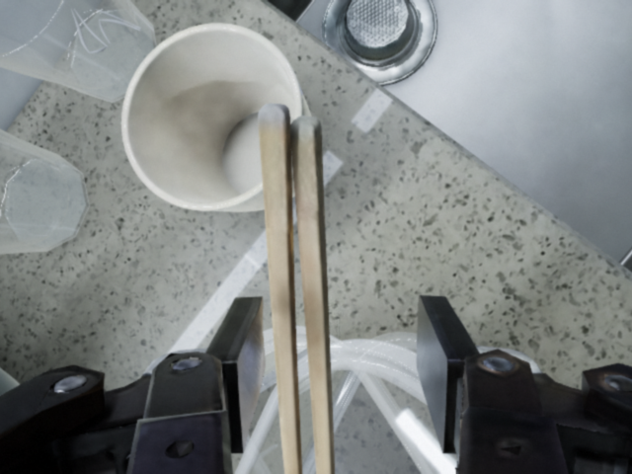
Please report the distance between the lens and the wooden chopstick located at (279, 270). It's 135 millimetres away.
Could you check which is nearer to the camera, pixel (359, 182) or pixel (217, 387)? Pixel (217, 387) is the nearer one.
need distance the wooden chopstick located at (279, 270) to pixel (568, 409) ~78 millimetres
